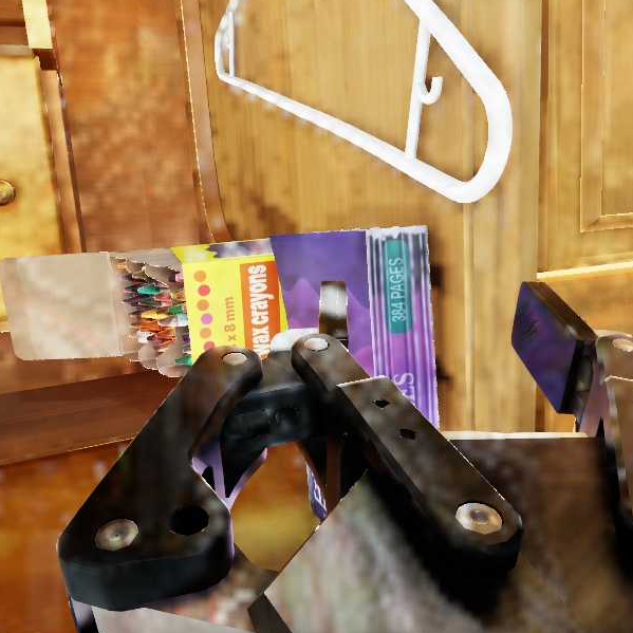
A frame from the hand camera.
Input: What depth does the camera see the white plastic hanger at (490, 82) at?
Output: 17.3cm from the camera.
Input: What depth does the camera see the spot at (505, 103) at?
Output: 17.1cm from the camera.
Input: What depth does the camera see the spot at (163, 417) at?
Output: 9.9cm from the camera.
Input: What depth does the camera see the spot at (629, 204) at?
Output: 22.1cm from the camera.
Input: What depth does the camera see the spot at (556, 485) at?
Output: 8.7cm from the camera.
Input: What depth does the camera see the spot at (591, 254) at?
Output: 22.5cm from the camera.
